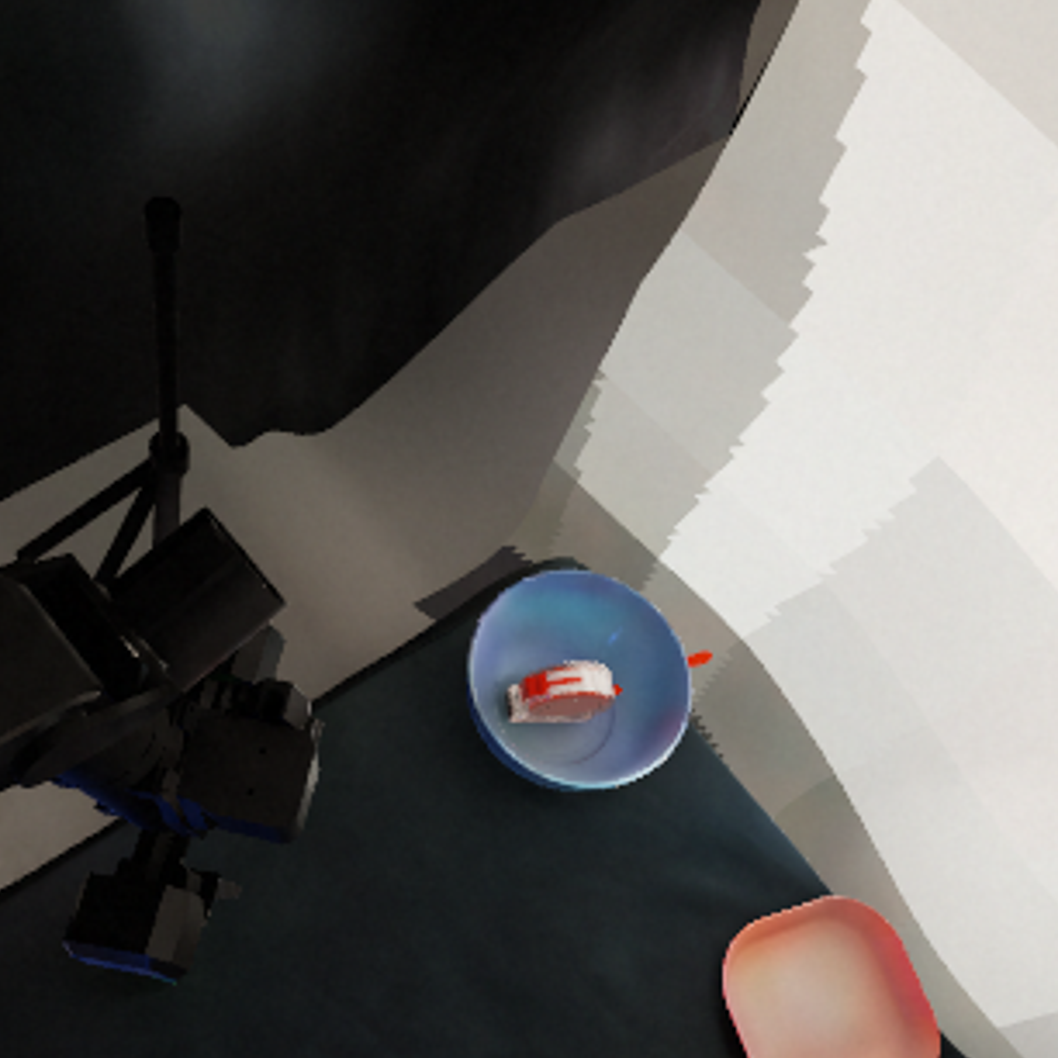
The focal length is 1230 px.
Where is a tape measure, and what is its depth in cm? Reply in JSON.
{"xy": [582, 689], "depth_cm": 78.9}
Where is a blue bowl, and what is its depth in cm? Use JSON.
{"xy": [641, 655], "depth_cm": 84.3}
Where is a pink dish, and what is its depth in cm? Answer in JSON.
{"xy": [866, 1011], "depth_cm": 81.4}
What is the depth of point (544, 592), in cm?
83.1
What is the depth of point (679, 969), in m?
0.806
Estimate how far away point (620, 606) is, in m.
0.833
